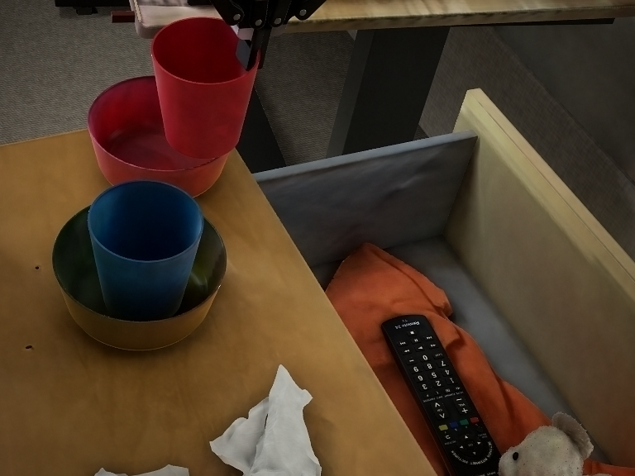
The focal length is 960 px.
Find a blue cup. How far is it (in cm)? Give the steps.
Position in the image: (131, 255)
Edge pixels: (95, 260), (199, 239)
Size in pixels = sqrt((199 - 95)^2 + (260 - 239)^2) = 106 px
True size ≈ 7.2 cm
Distance from the camera = focal length * true size / size in pixels = 960 * 7.2 / 106 = 65.2 cm
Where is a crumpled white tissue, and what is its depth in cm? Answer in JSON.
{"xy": [288, 457], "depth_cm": 60.6}
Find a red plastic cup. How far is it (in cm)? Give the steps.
Position in the image: (203, 105)
Edge pixels: (205, 16), (205, 158)
Size in pixels = 158 - 16 = 142 px
True size ≈ 10.4 cm
Distance from the camera = focal length * true size / size in pixels = 960 * 10.4 / 142 = 70.3 cm
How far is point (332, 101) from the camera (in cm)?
207.5
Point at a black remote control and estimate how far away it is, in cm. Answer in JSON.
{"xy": [436, 386], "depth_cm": 92.1}
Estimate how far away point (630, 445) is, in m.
0.902
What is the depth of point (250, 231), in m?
0.766
